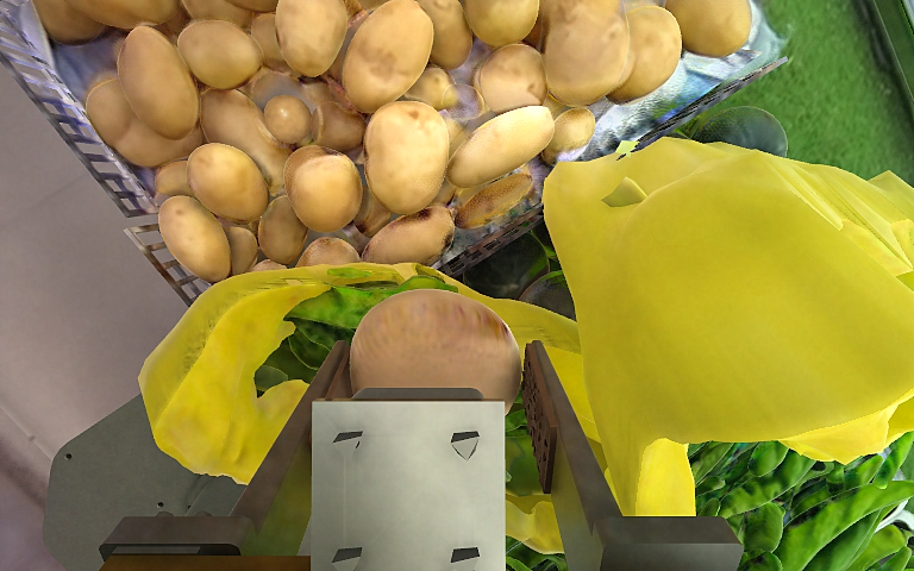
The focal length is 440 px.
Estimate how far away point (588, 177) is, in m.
0.407
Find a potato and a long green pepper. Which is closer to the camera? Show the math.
Potato: at (396, 63), depth: about 41.5 cm
Long green pepper: at (799, 552), depth: about 48.7 cm
Depths: 41.5 < 48.7
Closer: potato
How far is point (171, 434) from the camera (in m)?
0.275
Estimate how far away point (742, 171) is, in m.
0.237
